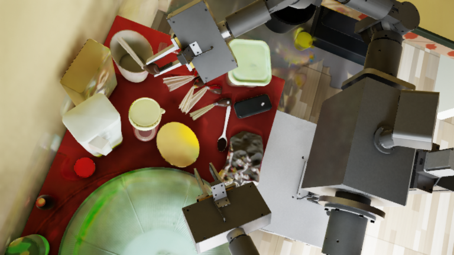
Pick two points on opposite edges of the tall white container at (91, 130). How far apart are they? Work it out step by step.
Actual size ~ 10.4 cm
Endpoints: (77, 141), (117, 111)
Size in the image = sqrt((117 - 77)**2 + (141 - 111)**2) = 50 px
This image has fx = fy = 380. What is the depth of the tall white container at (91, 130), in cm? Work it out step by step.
Distance from the camera = focal length * actual size / size in the image = 380 * 10.4 / 50 = 79.0 cm
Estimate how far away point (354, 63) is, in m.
2.313
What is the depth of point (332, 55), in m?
2.290
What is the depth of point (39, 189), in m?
1.067
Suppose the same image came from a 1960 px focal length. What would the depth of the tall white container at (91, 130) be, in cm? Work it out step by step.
Distance from the camera = focal length * actual size / size in the image = 1960 * 10.4 / 50 = 407.7 cm
